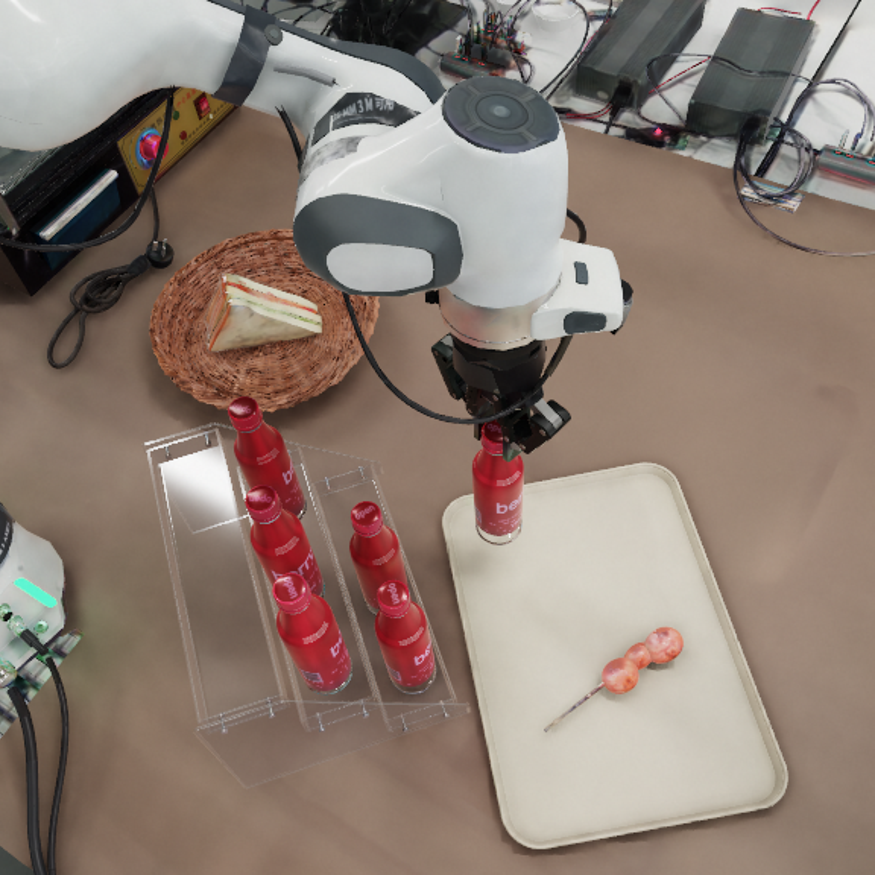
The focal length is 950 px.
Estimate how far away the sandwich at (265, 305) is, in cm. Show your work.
True span ≈ 13.5 cm
Edge pixels: (205, 314), (309, 299)
Span in the image = √((309 - 205)² + (314 - 299)²) = 105 px
Distance = focal length · true span / span in the image = 950 · 13.5 / 105 = 122.1 cm
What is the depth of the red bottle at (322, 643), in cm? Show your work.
True span ≈ 4.7 cm
Edge pixels: (291, 658), (341, 635)
Span in the image = √((341 - 291)² + (658 - 635)²) = 55 px
Distance = focal length · true span / span in the image = 950 · 4.7 / 55 = 81.2 cm
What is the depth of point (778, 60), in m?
1.405
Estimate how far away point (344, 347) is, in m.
1.220
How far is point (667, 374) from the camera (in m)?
1.158
